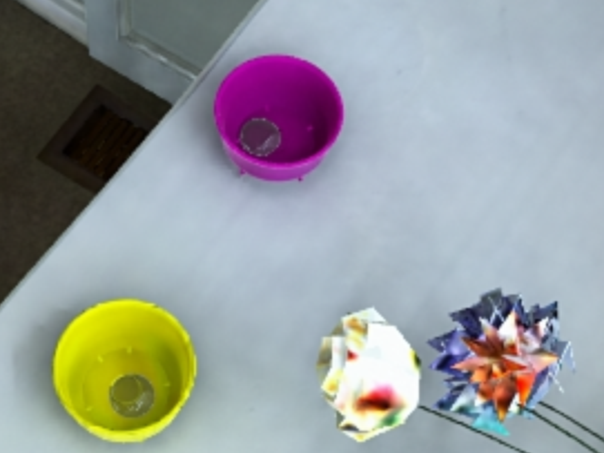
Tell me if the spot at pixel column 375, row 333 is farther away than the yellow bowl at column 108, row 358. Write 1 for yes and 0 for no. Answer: 0
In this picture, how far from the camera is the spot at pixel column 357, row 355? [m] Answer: 0.511 meters.
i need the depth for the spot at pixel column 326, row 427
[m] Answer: 0.664 meters or so.
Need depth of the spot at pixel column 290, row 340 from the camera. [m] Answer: Around 0.680 meters.
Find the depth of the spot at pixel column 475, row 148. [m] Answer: 0.730 meters from the camera.
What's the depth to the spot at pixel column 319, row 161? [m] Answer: About 0.699 meters.
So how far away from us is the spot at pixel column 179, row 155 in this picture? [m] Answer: It's 0.716 meters away.
